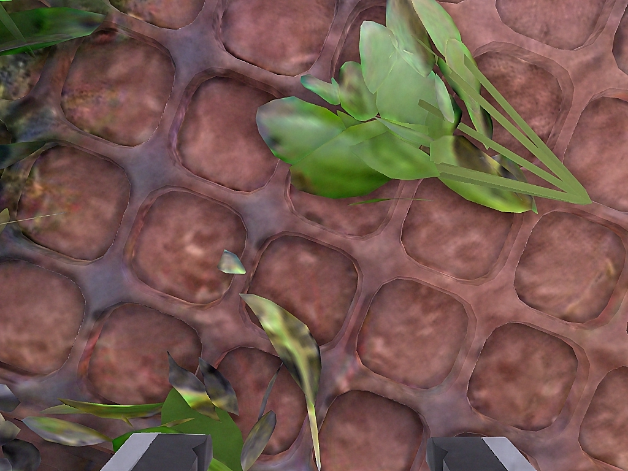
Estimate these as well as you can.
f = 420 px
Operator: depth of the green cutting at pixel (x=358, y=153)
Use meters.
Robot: About 0.131 meters.
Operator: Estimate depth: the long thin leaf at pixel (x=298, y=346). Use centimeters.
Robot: It's 14.1 centimeters away.
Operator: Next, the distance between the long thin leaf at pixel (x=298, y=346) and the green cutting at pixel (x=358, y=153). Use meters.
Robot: They're about 0.067 meters apart.
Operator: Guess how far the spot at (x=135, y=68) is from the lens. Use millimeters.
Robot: Looks like 144 millimeters.
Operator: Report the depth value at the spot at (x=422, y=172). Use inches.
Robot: Close to 5.2 inches.
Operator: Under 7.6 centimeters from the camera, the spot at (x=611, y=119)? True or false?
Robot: False.
